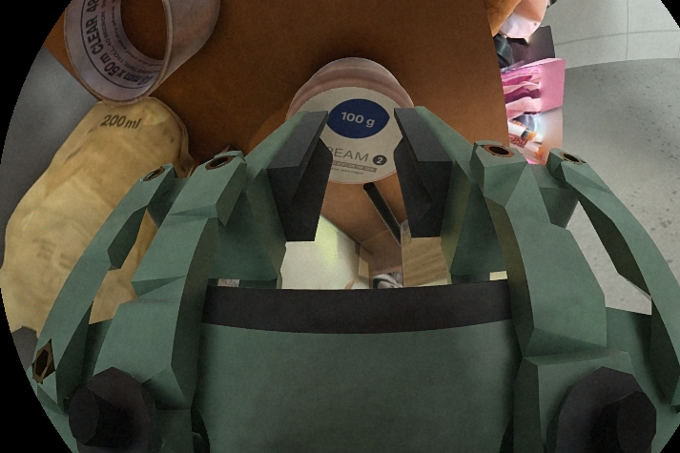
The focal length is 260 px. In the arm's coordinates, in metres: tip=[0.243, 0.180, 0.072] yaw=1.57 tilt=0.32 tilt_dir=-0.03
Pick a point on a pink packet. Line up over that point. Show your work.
Pink packet: at (536, 77)
Going straight down, the gripper lands at: (362, 102)
Offset right in the picture ≈ 0.287 m
Offset up in the picture ≈ -0.079 m (measured parallel to the ground, though from here the point appears above the landing spot)
Picture right, in the arm's axes = (cos(yaw), sin(yaw)) = (cos(1.57), sin(1.57)) = (0.001, 1.000)
Picture up, in the arm's axes = (-sin(yaw), cos(yaw)) = (-1.000, 0.001)
Move = offset right × picture right + offset up × picture up = 0.287 × (0.001, 1.000) + (-0.079) × (-1.000, 0.001) = (0.079, 0.287) m
Target = tip + move = (0.243, 0.180) + (0.079, 0.287) = (0.322, 0.467) m
Distance to move = √(0.079² + 0.287²) = 0.298 m
Lined up to begin with (within 0.02 m)? 0.298 ≥ 0.02, so no
